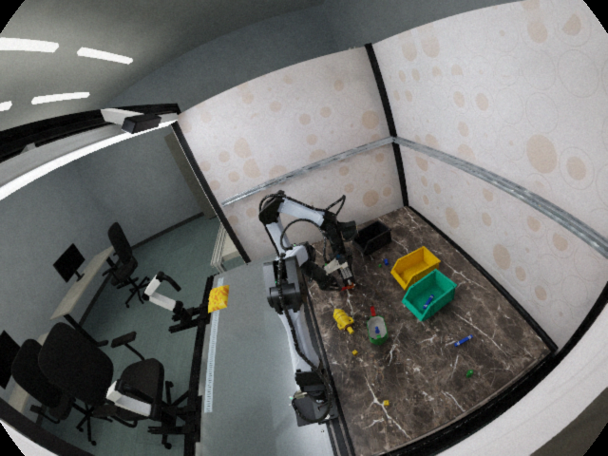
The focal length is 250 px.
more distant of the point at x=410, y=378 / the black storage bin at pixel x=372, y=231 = black storage bin at pixel x=372, y=231
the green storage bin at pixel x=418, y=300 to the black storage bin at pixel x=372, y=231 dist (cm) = 48.8
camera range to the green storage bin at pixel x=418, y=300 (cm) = 85.4
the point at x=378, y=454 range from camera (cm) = 45.9
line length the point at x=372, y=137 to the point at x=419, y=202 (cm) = 45.1
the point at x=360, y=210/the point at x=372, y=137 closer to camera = point at x=372, y=137
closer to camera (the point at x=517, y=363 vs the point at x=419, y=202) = point at x=517, y=363
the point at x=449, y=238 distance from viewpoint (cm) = 108.6
